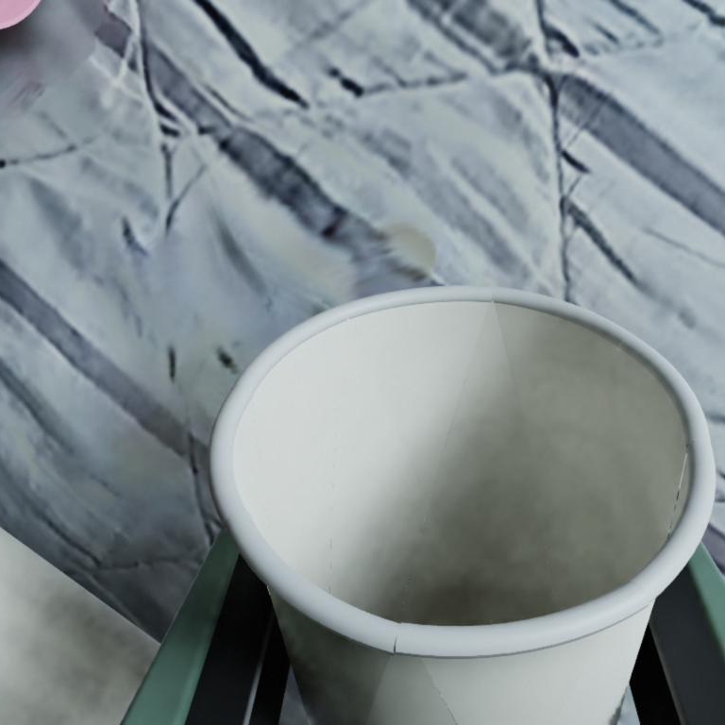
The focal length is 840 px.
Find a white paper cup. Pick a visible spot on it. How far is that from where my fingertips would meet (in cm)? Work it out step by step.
Where the fingertips would meet: pixel (455, 561), depth: about 15.4 cm
White paper cup: pixel (535, 442), depth: about 15.3 cm
Forward = object depth - fingertip depth = 15.3 - 15.4 = -0.1 cm
Right of the fingertips: about 1.5 cm
Down from the fingertips: about -2.2 cm
Distance = sqrt(forward^2 + right^2 + down^2) = sqrt((-0.1)^2 + 1.5^2 + (-2.2)^2) = 2.7 cm
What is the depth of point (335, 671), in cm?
10.2
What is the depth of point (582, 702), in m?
0.105
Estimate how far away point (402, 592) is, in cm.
17.3
